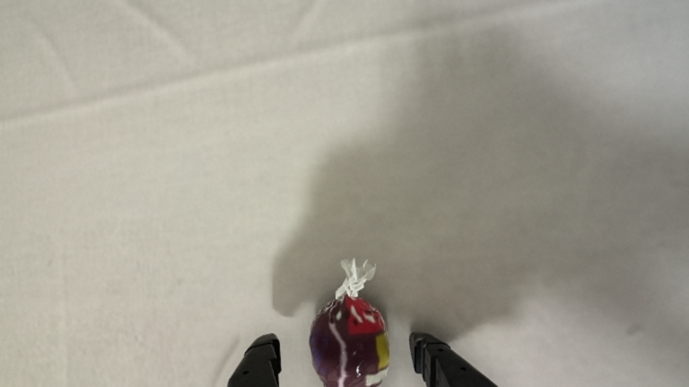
> Say whether I should move up or down, in my camera's view, to point at point (421, 214).
It has to go up to point at point (421, 214).
> Compute the distance along the gripper's forward axis from the finger tips to point (371, 155).
17 millimetres from the fingertips.
> How far do I shift left or right to line up with point (539, 4)?
That's 57 millimetres right.
> What lateral offset separates point (421, 214) from the gripper's fingertips?
Close to 18 millimetres right.
